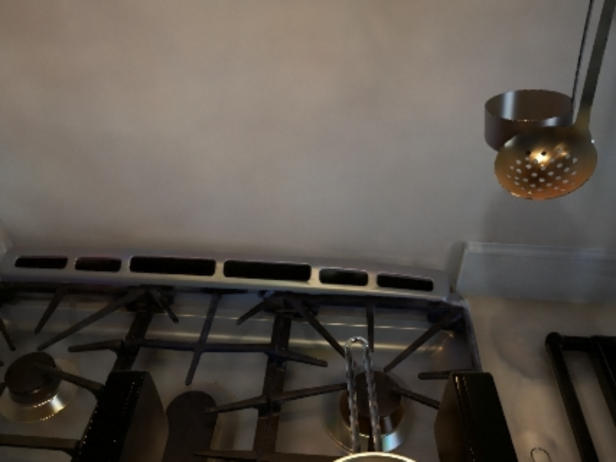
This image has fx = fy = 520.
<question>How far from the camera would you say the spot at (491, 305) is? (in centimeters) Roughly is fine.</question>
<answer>Roughly 83 centimeters.</answer>
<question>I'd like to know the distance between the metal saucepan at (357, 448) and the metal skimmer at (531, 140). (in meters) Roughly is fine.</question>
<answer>Best guess: 0.33 meters.</answer>
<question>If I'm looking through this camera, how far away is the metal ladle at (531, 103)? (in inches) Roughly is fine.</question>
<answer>I'd say 19 inches.</answer>
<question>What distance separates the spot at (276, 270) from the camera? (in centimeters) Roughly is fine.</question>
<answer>Roughly 80 centimeters.</answer>
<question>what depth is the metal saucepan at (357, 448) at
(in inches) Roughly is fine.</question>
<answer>About 20 inches.</answer>
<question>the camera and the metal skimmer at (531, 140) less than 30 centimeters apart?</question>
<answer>no</answer>
